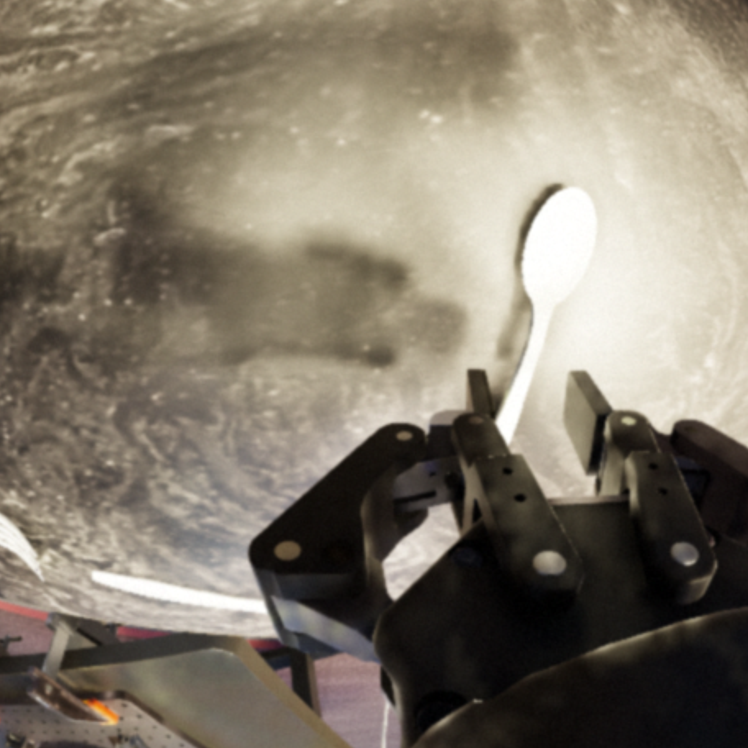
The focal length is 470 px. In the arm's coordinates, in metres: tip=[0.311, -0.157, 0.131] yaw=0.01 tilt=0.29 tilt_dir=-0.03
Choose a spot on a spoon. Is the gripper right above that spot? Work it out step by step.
Spoon: pixel (566, 209)
Where the gripper would land: (483, 355)
Error right in the image ~ 0.035 m
Error up in the image ~ 0.065 m
Image right, in the arm's axes = (cos(yaw), sin(yaw)) = (cos(0.01), sin(0.01)) = (1.000, 0.010)
Image up, in the arm's axes = (-sin(yaw), cos(yaw)) = (-0.010, 1.000)
Move = error right * image right + error up * image up = 0.035 * (1.000, 0.010) + 0.065 * (-0.010, 1.000) = (0.034, 0.065) m
New position = tip + move = (0.311, -0.157) + (0.034, 0.065) = (0.345, -0.092) m
Length of the move = sqrt(0.034**2 + 0.065**2) = 0.073 m
Lined up (within 0.02 m)? 0.073 >= 0.02, so no
